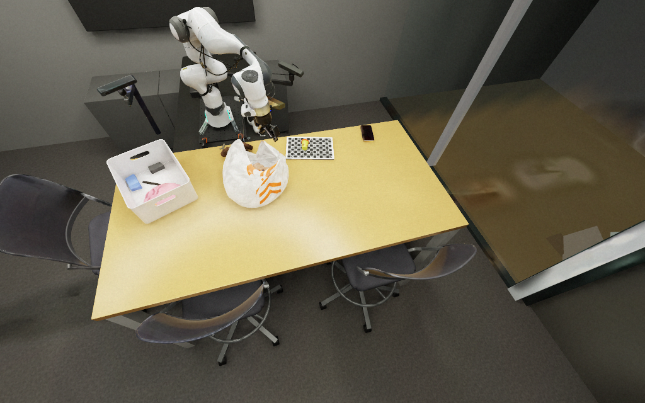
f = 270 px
### depth from camera for the white basket at column 176, row 175
Use metres.
approx. 1.52 m

### Which one's further back, the white plastic bag at column 248, row 188 or the chair at column 390, row 269?
the chair

### Checking: how far is the spot at pixel column 258, row 161 from my camera right now? Use metres.
approx. 1.58 m

